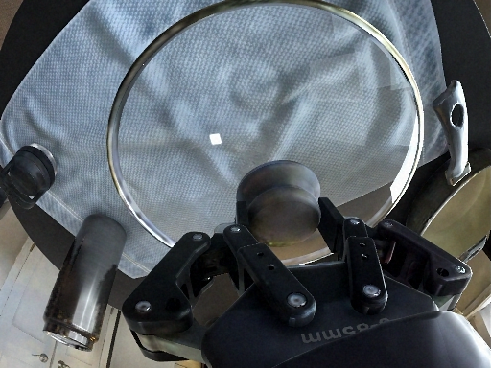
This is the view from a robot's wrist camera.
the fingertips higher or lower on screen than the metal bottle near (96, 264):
Higher
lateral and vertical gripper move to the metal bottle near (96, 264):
234 mm to the left / 133 mm down
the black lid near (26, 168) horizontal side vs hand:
Left
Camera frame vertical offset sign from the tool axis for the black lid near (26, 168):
Up
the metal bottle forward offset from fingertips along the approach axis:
99 mm
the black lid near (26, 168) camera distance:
243 mm
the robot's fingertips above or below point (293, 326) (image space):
Above
